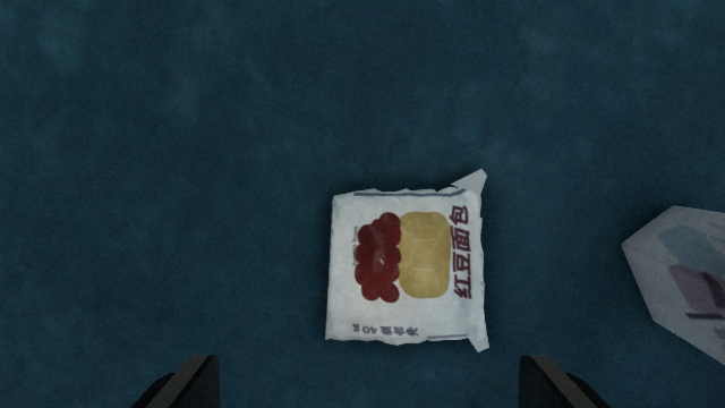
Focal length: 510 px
The surface at 672,268: more than 600mm from the lens or not? Reply YES or NO.

NO.

Which sits closer to the camera, the surface at 426,328 or the surface at 565,405, in this frame?

surface at 565,405

Which object has the greater depth, the surface at 393,304 or the surface at 175,396?

surface at 393,304

